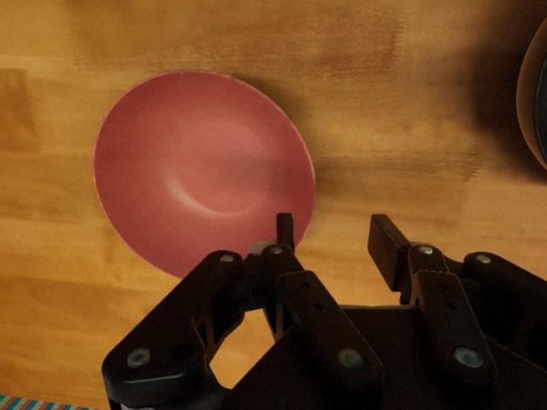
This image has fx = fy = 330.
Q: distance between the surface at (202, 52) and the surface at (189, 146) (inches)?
Measured in 3D, the distance from the surface at (202, 52) to the surface at (189, 146) is 3.1 in.
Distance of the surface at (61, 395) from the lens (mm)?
The distance from the camera to the surface at (61, 395) is 473 mm.
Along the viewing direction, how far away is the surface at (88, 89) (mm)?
The z-distance from the camera to the surface at (88, 89) is 293 mm.
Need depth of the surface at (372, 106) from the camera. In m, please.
From the viewpoint of this photo, the surface at (372, 106) is 0.269 m away.
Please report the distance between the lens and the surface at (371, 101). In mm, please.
The distance between the lens and the surface at (371, 101) is 268 mm.
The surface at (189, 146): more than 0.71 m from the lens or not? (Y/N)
N
